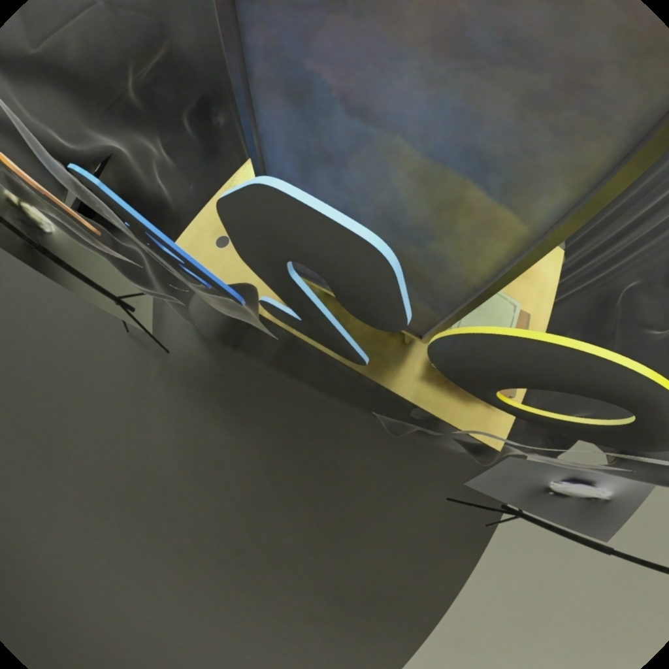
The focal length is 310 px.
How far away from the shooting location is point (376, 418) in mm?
1513

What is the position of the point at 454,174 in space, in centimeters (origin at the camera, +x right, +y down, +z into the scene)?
(12.1, -16.1, 27.2)

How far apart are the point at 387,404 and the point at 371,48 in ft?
4.89

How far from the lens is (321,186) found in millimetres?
399

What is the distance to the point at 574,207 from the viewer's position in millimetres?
212

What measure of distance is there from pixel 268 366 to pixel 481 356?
140.6 cm

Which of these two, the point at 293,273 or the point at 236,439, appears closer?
the point at 293,273

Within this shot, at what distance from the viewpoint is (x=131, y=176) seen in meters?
0.79

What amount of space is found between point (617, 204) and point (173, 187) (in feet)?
8.13

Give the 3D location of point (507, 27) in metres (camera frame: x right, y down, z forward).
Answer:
(0.117, -0.207, 0.112)

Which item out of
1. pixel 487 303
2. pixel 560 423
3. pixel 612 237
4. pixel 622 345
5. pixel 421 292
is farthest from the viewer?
pixel 612 237

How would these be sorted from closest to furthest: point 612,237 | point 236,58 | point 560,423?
point 236,58 → point 560,423 → point 612,237

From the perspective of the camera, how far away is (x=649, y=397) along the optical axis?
0.13 m

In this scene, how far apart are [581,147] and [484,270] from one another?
22.8cm

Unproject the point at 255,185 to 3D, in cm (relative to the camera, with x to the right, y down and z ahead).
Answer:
(-3.8, -7.1, 13.5)

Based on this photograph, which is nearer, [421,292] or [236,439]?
[421,292]

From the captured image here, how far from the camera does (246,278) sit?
0.87 m

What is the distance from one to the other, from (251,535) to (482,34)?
1.81m

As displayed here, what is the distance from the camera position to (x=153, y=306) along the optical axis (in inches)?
63.48

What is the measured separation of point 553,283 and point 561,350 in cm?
101.3

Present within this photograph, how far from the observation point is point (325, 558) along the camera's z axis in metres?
1.32

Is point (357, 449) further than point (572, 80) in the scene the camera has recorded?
Yes

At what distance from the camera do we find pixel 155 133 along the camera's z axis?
0.96m
